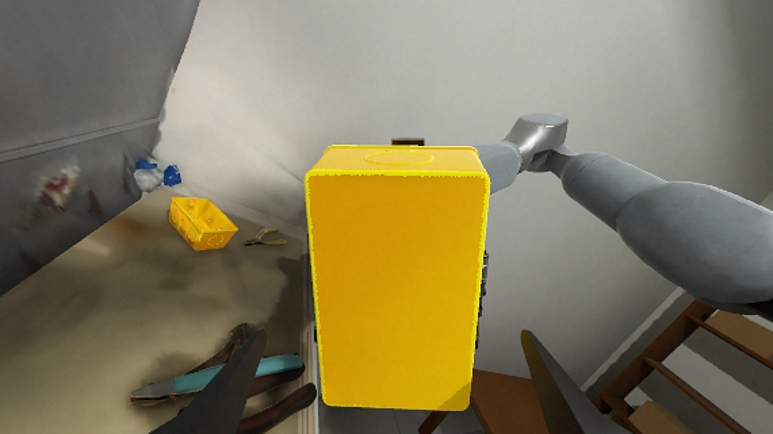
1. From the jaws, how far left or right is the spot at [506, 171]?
0.185 m to the right
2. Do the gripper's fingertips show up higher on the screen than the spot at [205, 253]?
no
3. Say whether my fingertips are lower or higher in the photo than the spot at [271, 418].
higher
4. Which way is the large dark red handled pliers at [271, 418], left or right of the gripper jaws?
left
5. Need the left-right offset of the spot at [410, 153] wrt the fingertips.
0.007 m to the right
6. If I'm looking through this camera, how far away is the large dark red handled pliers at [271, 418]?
0.294 m
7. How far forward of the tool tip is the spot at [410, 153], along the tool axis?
0.035 m
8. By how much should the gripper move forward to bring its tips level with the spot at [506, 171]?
0.354 m
